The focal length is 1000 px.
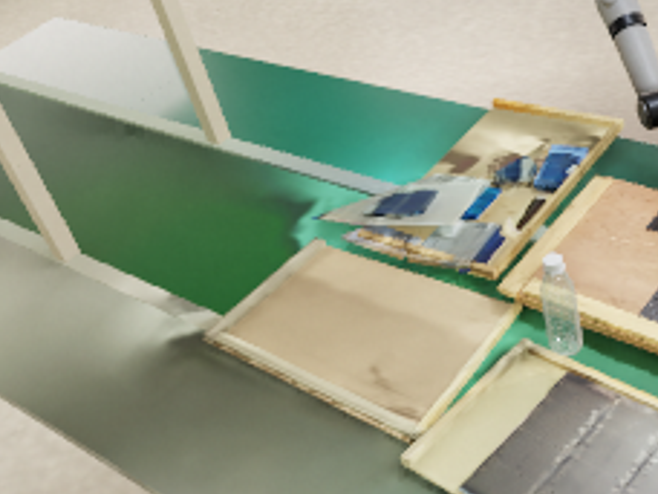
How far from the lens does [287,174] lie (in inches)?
85.00

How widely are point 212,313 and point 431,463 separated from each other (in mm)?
583

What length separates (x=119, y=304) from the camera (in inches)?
76.27

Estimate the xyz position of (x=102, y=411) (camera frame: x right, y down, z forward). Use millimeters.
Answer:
(-379, 277, 1714)

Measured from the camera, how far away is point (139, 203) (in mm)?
2223

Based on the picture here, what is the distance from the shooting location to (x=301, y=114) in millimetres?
2329

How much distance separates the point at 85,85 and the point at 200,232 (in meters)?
0.88

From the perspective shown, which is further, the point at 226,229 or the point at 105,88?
the point at 105,88

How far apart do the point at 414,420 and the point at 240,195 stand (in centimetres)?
80.7

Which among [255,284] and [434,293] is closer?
[434,293]

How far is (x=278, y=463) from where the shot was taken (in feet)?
4.97

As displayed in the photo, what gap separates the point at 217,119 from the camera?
2.29 m

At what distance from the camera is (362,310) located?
1736 millimetres

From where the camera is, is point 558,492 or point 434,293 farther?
point 434,293

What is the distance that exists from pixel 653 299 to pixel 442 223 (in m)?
0.43

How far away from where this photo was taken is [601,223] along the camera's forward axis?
166.9 centimetres

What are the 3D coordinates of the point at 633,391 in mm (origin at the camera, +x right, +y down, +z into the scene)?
(443, 210, 1422)
